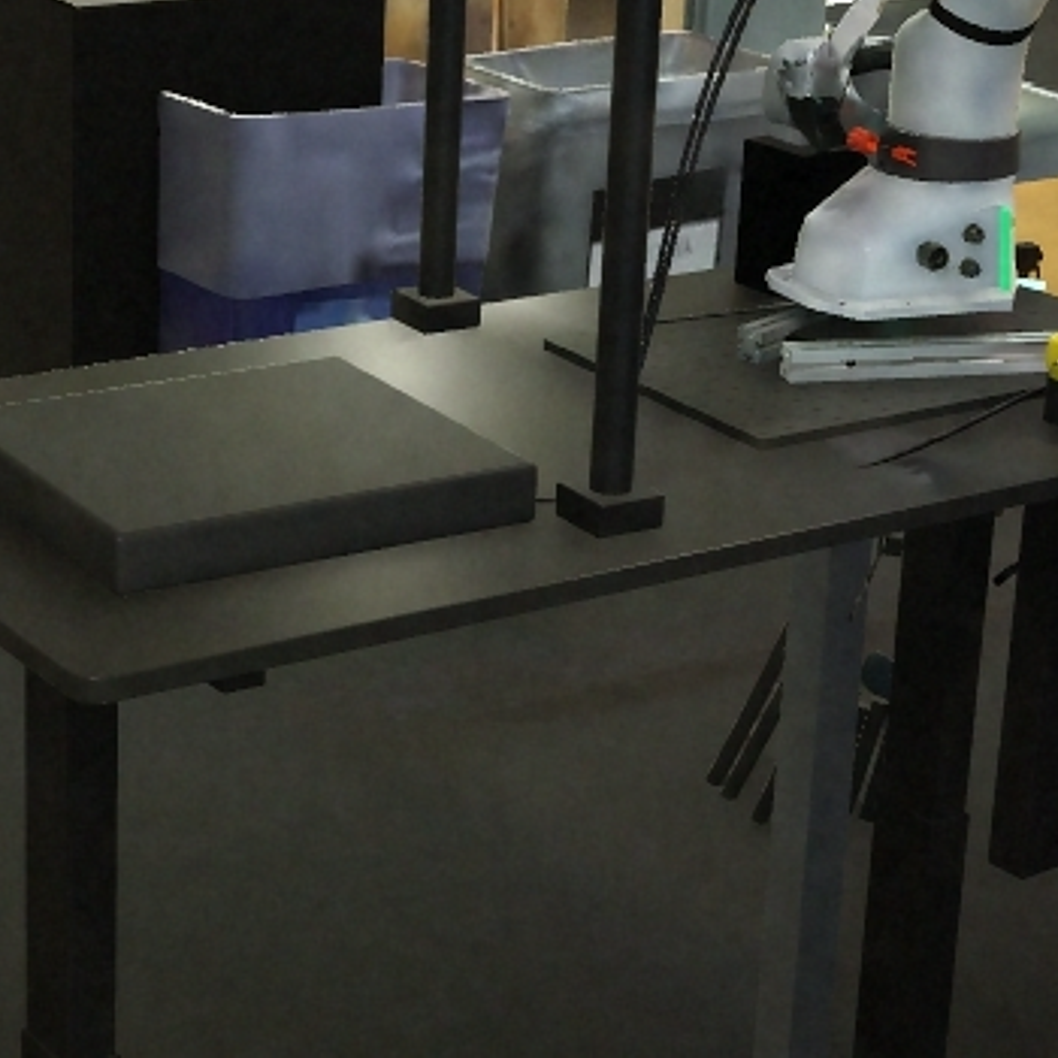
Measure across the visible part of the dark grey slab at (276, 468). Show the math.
Physical span ≈ 36.7 cm
Edges: (0, 509), (483, 438)
Span in the image = √((483 - 0)² + (509 - 438)²) = 488 px
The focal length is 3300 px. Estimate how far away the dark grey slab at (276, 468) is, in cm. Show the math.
Depth = focal length × physical span / span in the image = 3300 × 36.7 / 488 = 248.2 cm
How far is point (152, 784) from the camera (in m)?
4.332
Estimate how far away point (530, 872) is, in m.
4.131
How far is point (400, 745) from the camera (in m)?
4.480
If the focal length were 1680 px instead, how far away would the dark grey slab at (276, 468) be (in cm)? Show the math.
Depth = focal length × physical span / span in the image = 1680 × 36.7 / 488 = 126.3 cm
